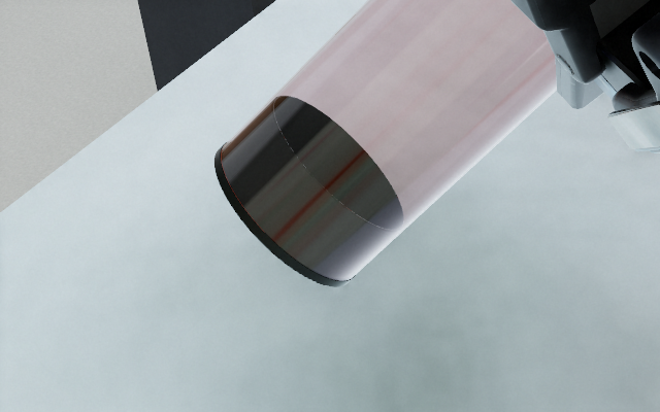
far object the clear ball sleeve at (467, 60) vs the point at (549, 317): point at (549, 317)
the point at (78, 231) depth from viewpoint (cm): 41.3
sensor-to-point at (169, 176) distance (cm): 42.7
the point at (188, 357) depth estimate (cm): 37.1
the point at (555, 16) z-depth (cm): 26.3
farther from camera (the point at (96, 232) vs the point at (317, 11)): point at (317, 11)
